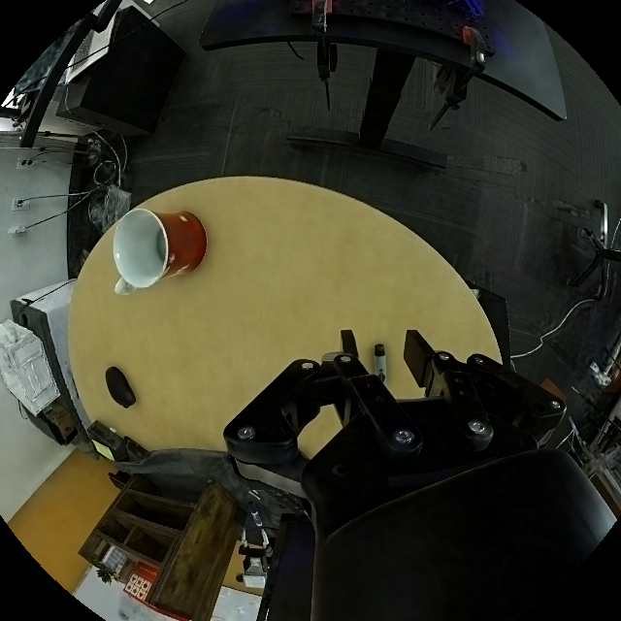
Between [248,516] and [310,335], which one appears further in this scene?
[248,516]

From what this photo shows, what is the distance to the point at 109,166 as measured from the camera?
976mm

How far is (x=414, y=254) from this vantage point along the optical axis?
0.297 m

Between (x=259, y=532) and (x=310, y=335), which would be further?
(x=259, y=532)

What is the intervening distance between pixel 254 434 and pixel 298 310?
26.7 cm

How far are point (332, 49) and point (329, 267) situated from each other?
15.45 inches

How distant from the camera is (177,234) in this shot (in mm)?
254

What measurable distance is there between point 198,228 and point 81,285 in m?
0.333

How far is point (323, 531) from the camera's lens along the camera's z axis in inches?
1.70

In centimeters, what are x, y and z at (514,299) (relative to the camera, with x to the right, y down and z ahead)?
(98.9, -5.4, 96.4)

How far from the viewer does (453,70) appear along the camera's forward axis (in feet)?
0.745

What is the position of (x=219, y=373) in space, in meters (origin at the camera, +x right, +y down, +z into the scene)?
(-0.145, 0.100, 0.383)

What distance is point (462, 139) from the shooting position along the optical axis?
78.9 cm

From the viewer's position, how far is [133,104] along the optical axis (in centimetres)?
67.2

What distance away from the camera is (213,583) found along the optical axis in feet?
0.975

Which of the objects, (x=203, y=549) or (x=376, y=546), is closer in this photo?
(x=376, y=546)

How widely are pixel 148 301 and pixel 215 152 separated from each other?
0.901m

